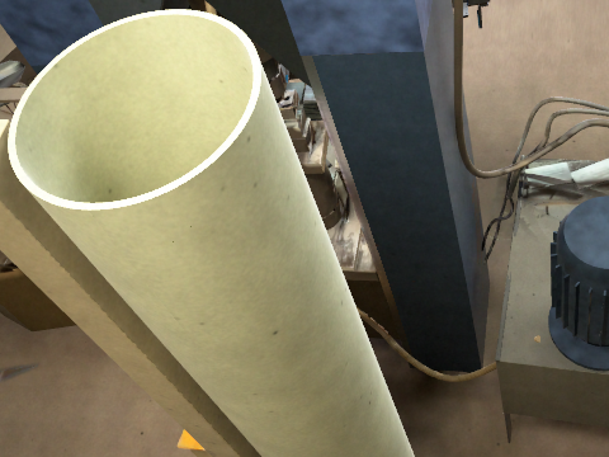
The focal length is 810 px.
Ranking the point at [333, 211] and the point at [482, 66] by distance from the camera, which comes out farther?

The farther one is the point at [482, 66].

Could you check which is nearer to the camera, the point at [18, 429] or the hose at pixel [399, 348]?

It looks like the hose at pixel [399, 348] is nearer.

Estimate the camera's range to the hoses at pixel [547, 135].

2.07 meters.

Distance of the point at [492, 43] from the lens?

It's 3.42 meters away.

